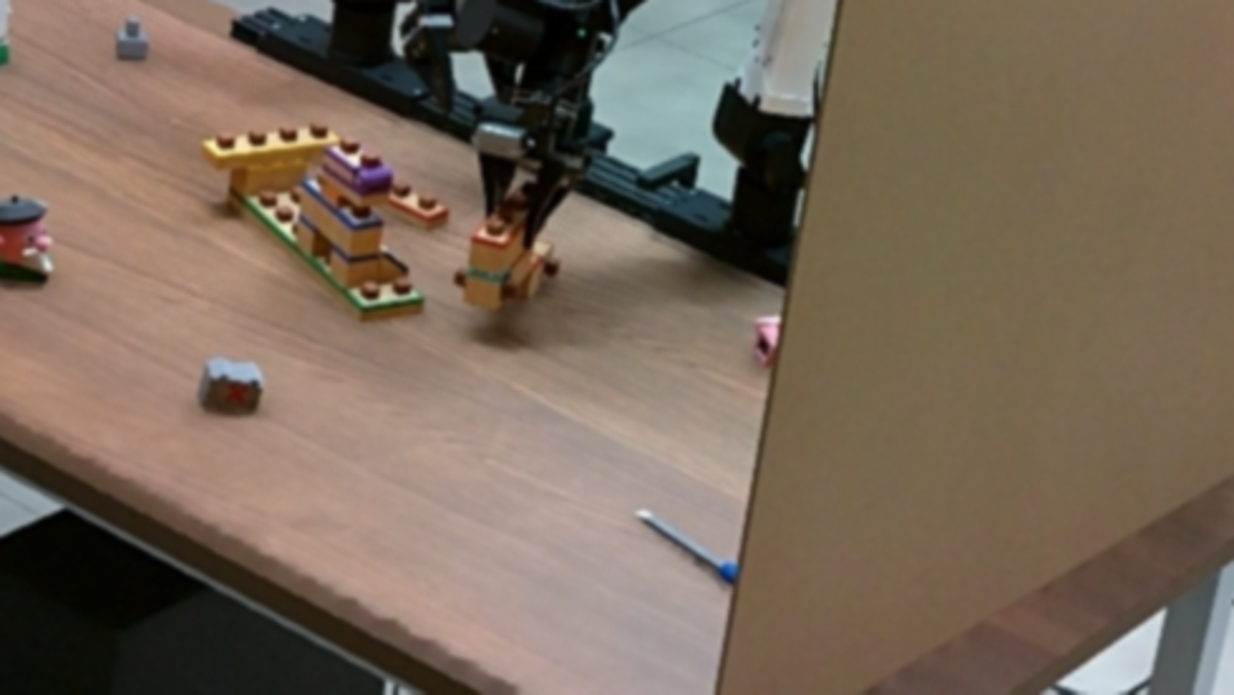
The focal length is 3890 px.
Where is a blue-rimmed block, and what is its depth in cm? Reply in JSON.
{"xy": [348, 225], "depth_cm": 340.3}
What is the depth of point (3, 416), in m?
3.155
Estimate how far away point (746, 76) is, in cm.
357.0
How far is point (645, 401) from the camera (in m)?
3.359
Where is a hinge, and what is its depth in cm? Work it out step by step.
Pixel: (376, 180)
Edges: (324, 148), (389, 197)
Apparent span = √((389 − 324)² + (197 − 148)²) = 81 px
Actual span ≈ 7.3 cm
Depth = focal length × actual span ÷ apparent span = 3890 × 7.3 ÷ 81 = 350.6 cm
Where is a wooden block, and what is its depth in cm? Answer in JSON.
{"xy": [243, 182], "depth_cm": 355.7}
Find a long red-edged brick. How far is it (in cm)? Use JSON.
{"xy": [497, 255], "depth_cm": 337.0}
